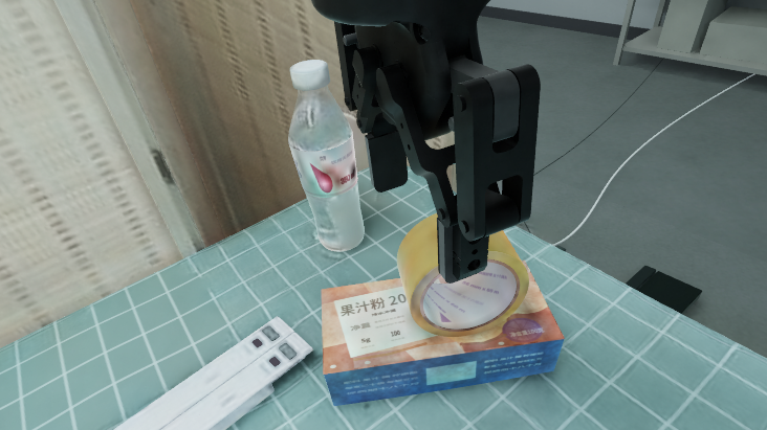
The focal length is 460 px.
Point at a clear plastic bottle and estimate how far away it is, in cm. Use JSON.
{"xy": [336, 220], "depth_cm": 51.7}
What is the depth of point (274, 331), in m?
0.444
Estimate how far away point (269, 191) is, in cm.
63.1
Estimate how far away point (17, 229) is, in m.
0.466
